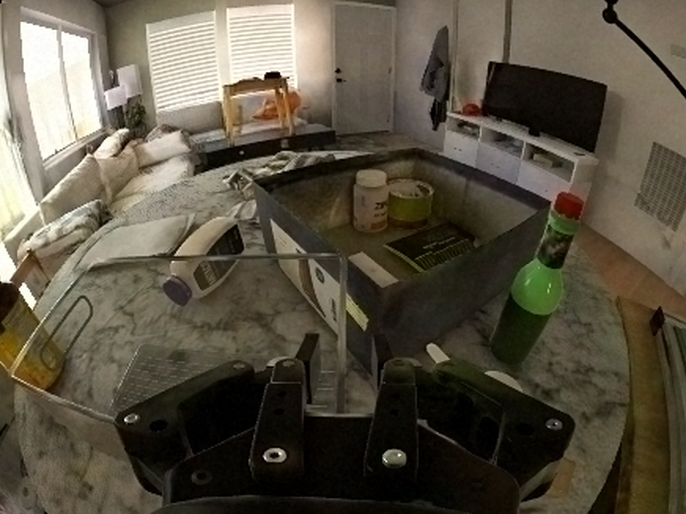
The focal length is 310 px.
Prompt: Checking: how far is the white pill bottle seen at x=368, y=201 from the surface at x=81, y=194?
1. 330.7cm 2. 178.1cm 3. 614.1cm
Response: 2.

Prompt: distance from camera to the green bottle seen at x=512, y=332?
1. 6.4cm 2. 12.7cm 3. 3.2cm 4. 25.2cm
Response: 4.

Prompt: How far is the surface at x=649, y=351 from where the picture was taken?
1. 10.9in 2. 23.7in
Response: 1.

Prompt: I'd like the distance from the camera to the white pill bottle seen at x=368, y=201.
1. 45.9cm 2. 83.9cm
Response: 1.

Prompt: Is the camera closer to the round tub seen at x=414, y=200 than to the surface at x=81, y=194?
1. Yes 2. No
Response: 1.

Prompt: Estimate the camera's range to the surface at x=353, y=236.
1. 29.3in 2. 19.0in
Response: 2.

